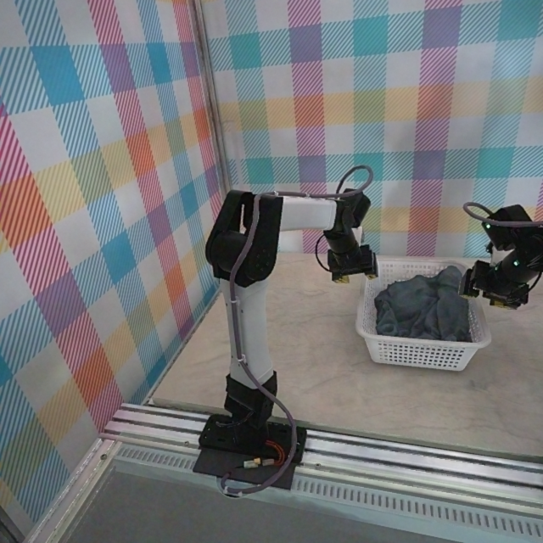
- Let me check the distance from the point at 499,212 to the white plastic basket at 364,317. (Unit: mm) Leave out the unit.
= 350
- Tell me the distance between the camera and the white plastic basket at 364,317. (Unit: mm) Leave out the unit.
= 902
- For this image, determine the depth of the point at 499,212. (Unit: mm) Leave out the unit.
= 697
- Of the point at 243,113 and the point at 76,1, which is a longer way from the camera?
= point at 243,113
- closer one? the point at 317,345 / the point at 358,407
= point at 358,407
